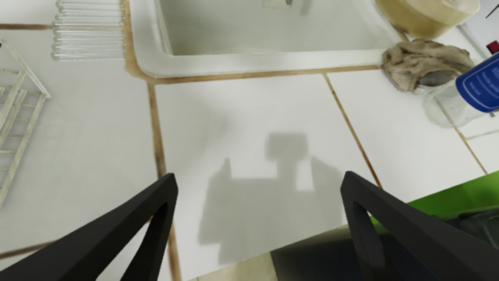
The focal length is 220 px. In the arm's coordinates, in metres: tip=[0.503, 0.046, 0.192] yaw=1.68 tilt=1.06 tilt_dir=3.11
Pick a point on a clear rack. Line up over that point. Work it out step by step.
Clear rack: at (8, 106)
Where the gripper would land: (227, 209)
Error right in the image ≈ -0.189 m
Error up in the image ≈ 0.068 m
Image right, in the arm's axes = (cos(yaw), sin(yaw)) = (cos(1.68), sin(1.68)) = (-0.109, 0.994)
Image up, in the arm's axes = (-sin(yaw), cos(yaw)) = (-0.994, -0.109)
Move = error right × image right + error up × image up = -0.189 × (-0.109, 0.994) + 0.068 × (-0.994, -0.109) = (-0.047, -0.195) m
New position = tip + move = (0.503, 0.046) + (-0.047, -0.195) = (0.456, -0.149) m
Length of the move = √((-0.047)² + (-0.195)²) = 0.201 m
Lined up before moving (within 0.02 m)? 0.201 ≥ 0.02, so no
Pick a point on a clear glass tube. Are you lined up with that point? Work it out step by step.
Clear glass tube: at (86, 53)
Where the gripper would land: (227, 209)
Error right in the image ≈ -0.170 m
Error up in the image ≈ 0.162 m
Image right, in the arm's axes = (cos(yaw), sin(yaw)) = (cos(1.68), sin(1.68)) = (-0.109, 0.994)
Image up, in the arm's axes = (-sin(yaw), cos(yaw)) = (-0.994, -0.109)
Move = error right × image right + error up × image up = -0.170 × (-0.109, 0.994) + 0.162 × (-0.994, -0.109) = (-0.142, -0.187) m
New position = tip + move = (0.503, 0.046) + (-0.142, -0.187) = (0.361, -0.141) m
Length of the move = √((-0.142)² + (-0.187)²) = 0.235 m
Lined up (within 0.02 m)? 0.235 ≥ 0.02, so no
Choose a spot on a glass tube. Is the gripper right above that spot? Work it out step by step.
Glass tube: at (92, 23)
Where the gripper would land: (227, 209)
Error right in the image ≈ -0.178 m
Error up in the image ≈ 0.210 m
Image right, in the arm's axes = (cos(yaw), sin(yaw)) = (cos(1.68), sin(1.68)) = (-0.109, 0.994)
Image up, in the arm's axes = (-sin(yaw), cos(yaw)) = (-0.994, -0.109)
Move = error right × image right + error up × image up = -0.178 × (-0.109, 0.994) + 0.210 × (-0.994, -0.109) = (-0.189, -0.200) m
New position = tip + move = (0.503, 0.046) + (-0.189, -0.200) = (0.314, -0.154) m
Length of the move = √((-0.189)² + (-0.200)²) = 0.275 m
Lined up (within 0.02 m)? 0.275 ≥ 0.02, so no
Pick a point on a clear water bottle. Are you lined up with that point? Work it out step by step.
Clear water bottle: at (463, 90)
Where the gripper would land: (227, 209)
Error right in the image ≈ 0.310 m
Error up in the image ≈ 0.161 m
Image right, in the arm's axes = (cos(yaw), sin(yaw)) = (cos(1.68), sin(1.68)) = (-0.109, 0.994)
Image up, in the arm's axes = (-sin(yaw), cos(yaw)) = (-0.994, -0.109)
Move = error right × image right + error up × image up = 0.310 × (-0.109, 0.994) + 0.161 × (-0.994, -0.109) = (-0.194, 0.291) m
New position = tip + move = (0.503, 0.046) + (-0.194, 0.291) = (0.309, 0.337) m
Length of the move = √((-0.194)² + 0.291²) = 0.350 m
Lined up (within 0.02 m)? 0.350 ≥ 0.02, so no
